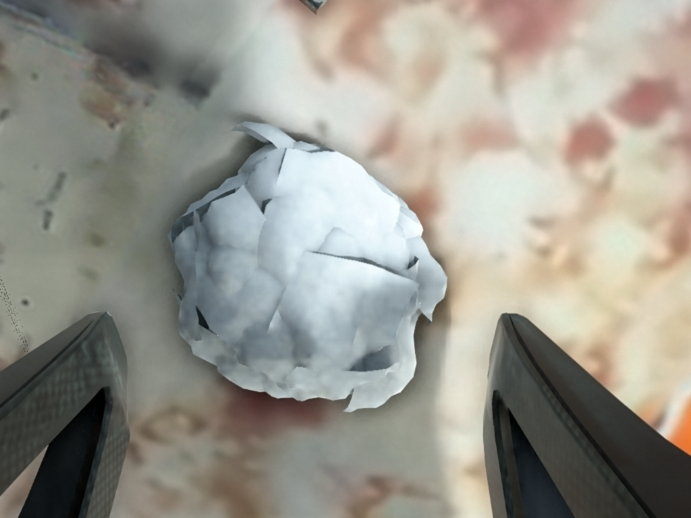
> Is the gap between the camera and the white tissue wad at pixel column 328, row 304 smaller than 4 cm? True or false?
False.
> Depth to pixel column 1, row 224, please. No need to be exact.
Somewhere near 12 cm.
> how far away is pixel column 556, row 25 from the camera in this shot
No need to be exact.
Roughly 11 cm from the viewpoint.
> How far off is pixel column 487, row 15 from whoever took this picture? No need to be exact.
Pixel column 487, row 15 sits about 11 cm away.
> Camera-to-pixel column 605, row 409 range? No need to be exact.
That's 7 cm.
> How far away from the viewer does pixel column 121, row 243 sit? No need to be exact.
Maybe 12 cm.
